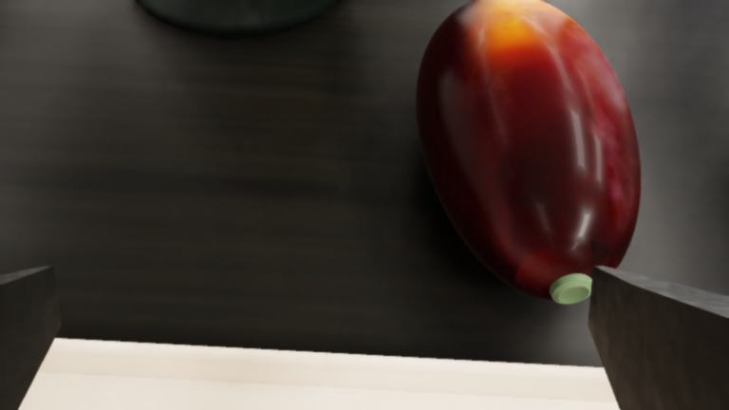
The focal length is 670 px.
* **range to pixel column 292, row 154 (centimetres):** 25
* **pixel column 461, row 69 depth (from camera) (centimetres):** 21
* **pixel column 425, row 46 depth value (centimetres):** 30
* **true distance the dark red mango seen at column 482, row 91 to pixel column 292, row 154 (centimetres):** 9
* **pixel column 565, row 329/pixel column 665, row 20 farther from lens:** pixel column 665, row 20
* **depth at pixel column 505, row 220 (centimetres):** 18
* **the dark red mango seen at column 482, row 91 vs pixel column 88, row 225 nearer:** dark red mango seen at column 482, row 91
